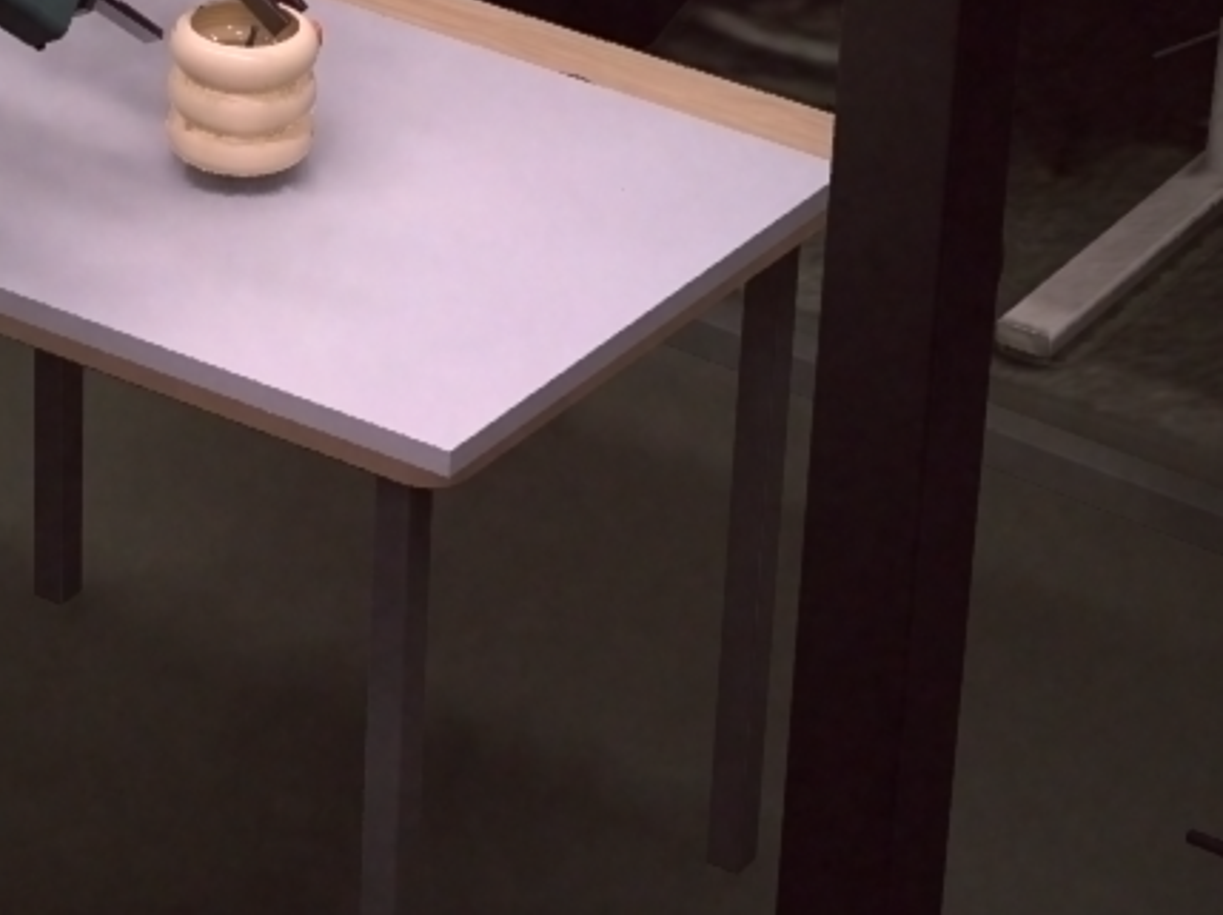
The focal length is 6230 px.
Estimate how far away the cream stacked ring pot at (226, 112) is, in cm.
434.8
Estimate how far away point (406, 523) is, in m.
4.183
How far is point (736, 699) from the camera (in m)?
4.732
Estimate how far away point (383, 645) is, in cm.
424.1
